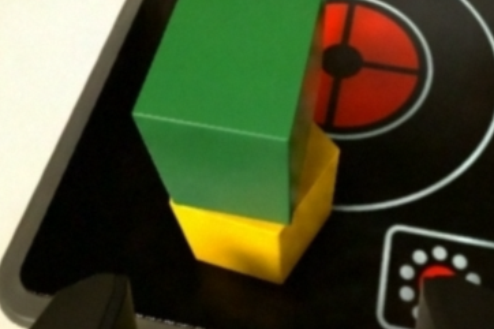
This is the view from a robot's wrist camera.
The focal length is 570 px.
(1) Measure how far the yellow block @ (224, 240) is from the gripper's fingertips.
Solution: Around 3 cm to the yellow block @ (224, 240).
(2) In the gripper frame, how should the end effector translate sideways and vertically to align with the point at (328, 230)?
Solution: Go 1 cm right and 2 cm down.
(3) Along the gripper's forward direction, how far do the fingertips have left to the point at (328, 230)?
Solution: Approximately 5 cm.
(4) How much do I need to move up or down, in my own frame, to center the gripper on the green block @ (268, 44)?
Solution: Moving 5 cm up aligns it.
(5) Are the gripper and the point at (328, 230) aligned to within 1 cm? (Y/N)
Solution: N.
